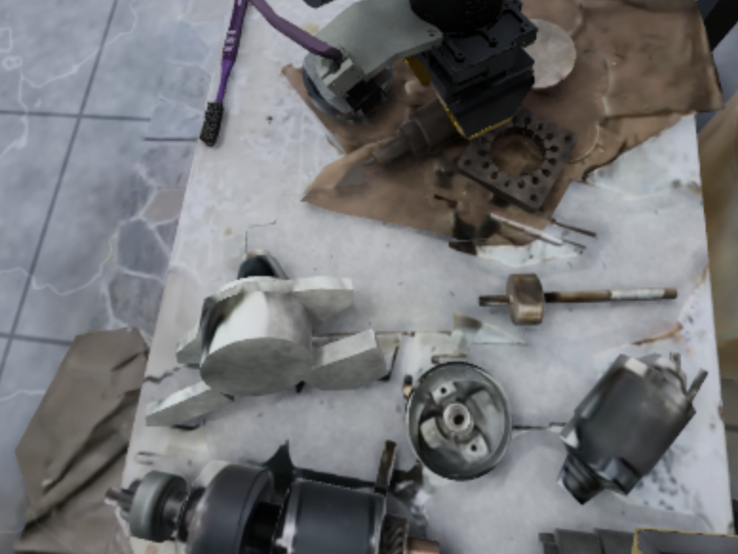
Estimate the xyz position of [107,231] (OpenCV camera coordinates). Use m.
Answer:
(-0.471, -0.089, 0.969)

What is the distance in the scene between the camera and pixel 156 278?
0.94 metres

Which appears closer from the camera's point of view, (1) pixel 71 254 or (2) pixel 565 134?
(2) pixel 565 134

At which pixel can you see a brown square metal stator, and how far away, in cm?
(535, 191), 40.3 cm

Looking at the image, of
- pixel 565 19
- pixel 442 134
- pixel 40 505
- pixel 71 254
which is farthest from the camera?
pixel 71 254

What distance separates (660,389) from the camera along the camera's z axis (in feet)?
1.13

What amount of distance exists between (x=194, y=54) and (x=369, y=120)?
741 mm

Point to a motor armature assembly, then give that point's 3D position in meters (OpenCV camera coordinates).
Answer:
(312, 551), at (-0.032, 0.148, 0.337)

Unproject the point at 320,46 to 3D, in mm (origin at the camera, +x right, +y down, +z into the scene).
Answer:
(-26, -123, 272)

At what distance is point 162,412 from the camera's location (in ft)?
1.27

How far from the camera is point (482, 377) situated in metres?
0.40

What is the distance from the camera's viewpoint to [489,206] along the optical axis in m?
0.42

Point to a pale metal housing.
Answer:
(255, 360)

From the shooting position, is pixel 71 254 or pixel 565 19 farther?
pixel 71 254

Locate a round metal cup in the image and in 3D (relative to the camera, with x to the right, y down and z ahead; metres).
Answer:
(480,419), at (0.075, 0.092, 0.396)

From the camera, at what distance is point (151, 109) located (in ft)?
3.29

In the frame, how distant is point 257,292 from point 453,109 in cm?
17.0

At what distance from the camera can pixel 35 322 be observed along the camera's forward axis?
3.132ft

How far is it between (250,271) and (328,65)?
172 millimetres

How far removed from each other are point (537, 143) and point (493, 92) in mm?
107

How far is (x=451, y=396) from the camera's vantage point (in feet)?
1.31

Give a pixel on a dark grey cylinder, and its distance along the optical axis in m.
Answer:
[632, 431], 0.342 m
